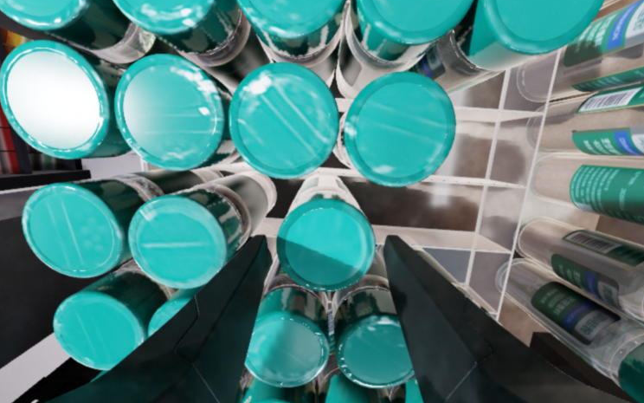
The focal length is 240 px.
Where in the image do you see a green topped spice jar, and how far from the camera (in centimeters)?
(67, 122), 8.7 centimeters

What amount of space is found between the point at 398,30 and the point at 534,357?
0.323ft

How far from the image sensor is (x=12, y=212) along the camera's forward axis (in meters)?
0.240

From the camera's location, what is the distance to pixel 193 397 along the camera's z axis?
4.9 cm

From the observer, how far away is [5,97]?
0.277 feet

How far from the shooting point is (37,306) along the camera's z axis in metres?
0.249

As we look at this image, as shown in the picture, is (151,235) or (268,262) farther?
(268,262)

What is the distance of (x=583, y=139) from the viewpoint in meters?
0.158

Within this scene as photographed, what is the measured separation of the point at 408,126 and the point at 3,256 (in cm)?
37.0

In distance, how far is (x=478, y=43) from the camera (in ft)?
0.297

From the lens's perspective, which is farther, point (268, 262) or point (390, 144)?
point (268, 262)

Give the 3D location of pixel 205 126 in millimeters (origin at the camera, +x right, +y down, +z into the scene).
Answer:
(-44, -28, 87)

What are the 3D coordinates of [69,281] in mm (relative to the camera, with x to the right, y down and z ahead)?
(-307, 96, 281)

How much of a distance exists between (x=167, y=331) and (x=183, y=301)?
0.055 metres

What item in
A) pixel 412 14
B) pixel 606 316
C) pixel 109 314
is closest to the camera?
pixel 412 14

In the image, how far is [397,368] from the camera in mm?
111

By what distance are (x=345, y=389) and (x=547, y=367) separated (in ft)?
0.342

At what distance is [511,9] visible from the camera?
3.17 inches
